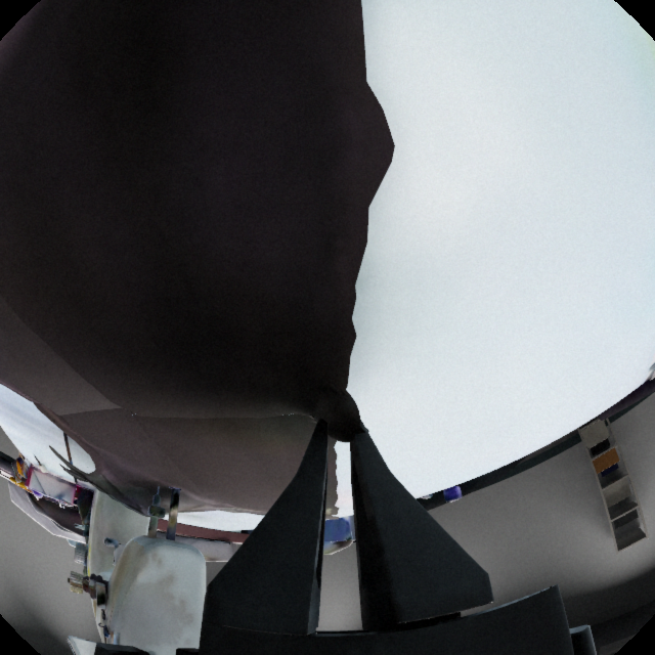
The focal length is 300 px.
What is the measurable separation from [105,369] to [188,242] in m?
0.067

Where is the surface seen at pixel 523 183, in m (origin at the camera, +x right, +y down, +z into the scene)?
(0.054, -0.039, 0.063)

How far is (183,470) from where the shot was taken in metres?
0.170

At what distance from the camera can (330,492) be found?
18.8 centimetres

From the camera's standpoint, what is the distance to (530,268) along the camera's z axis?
0.085 metres

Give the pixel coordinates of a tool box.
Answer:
(63, 490)

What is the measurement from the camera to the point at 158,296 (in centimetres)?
7.2

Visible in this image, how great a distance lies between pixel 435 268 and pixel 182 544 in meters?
0.236

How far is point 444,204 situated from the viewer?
2.72 inches

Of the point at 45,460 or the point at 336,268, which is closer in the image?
the point at 336,268

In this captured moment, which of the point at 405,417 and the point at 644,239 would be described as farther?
the point at 405,417

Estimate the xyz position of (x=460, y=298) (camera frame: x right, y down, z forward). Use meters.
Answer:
(0.044, -0.010, 0.094)

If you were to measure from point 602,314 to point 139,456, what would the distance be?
0.280 meters

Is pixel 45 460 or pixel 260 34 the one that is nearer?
pixel 260 34

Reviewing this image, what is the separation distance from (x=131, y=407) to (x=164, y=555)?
0.130 meters

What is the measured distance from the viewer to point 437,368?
123 mm

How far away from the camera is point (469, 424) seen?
0.575 feet

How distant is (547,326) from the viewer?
10.8cm
